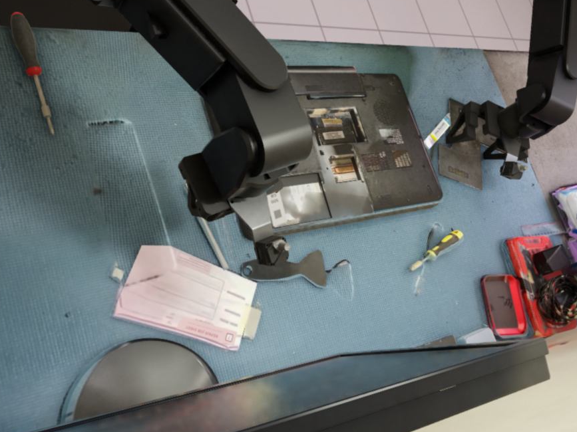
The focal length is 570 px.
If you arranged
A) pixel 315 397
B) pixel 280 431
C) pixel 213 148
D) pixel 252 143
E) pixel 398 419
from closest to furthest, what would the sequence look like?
pixel 280 431
pixel 398 419
pixel 315 397
pixel 252 143
pixel 213 148

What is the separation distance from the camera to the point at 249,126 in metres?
0.505

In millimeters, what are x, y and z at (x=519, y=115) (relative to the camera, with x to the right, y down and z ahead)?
(377, -164, 928)

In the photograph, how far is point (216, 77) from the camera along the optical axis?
1.736ft

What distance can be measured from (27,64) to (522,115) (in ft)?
2.412

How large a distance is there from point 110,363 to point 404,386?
377 millimetres

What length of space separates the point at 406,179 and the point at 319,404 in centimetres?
62.8

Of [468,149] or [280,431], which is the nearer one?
[280,431]

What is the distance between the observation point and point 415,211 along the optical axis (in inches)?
37.41

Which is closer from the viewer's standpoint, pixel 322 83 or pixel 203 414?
pixel 203 414

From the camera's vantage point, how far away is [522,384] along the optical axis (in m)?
0.438

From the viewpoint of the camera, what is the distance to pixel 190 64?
51.5 centimetres

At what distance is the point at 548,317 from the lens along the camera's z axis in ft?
3.192

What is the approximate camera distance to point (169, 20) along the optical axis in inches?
19.21

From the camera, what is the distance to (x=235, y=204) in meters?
0.585

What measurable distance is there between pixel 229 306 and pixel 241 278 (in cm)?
4.1

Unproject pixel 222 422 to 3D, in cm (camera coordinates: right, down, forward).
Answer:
(-4.3, 13.6, 37.5)
